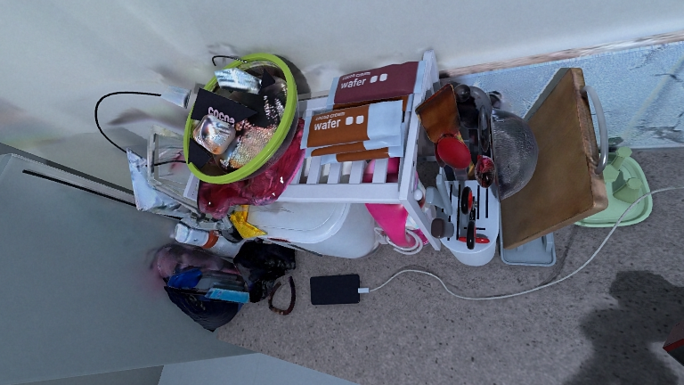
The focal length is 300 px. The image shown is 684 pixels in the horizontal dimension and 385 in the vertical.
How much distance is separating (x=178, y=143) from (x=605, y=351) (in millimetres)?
955

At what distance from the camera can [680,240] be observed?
55.9cm

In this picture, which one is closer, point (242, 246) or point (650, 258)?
point (650, 258)

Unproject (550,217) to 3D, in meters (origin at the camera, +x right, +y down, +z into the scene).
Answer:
(0.323, 0.038, 0.470)

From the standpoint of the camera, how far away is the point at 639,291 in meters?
0.558

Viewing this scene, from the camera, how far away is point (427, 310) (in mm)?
699

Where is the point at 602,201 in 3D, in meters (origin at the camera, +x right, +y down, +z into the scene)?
(0.316, 0.011, 0.369)

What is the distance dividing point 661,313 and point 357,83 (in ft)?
2.188

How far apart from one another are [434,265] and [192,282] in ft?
2.016

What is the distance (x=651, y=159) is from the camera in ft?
2.035

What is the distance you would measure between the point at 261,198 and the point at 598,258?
66.7 centimetres

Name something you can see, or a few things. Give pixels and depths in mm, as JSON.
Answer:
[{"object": "orange snack packets", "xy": [342, 131], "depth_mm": 459}, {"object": "wooden cutting board", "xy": [564, 121], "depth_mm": 448}, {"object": "white shelf rack", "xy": [329, 190], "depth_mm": 516}, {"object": "wafer bar", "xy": [388, 79], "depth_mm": 481}, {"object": "bowl", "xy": [211, 171], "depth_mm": 567}]

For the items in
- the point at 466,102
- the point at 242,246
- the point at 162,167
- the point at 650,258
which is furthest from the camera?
the point at 242,246

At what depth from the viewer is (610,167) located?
1.853ft

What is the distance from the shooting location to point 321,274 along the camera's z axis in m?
0.847

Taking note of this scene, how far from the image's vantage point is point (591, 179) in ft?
1.247

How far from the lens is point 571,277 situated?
1.995ft

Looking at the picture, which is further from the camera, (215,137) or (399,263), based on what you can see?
(399,263)
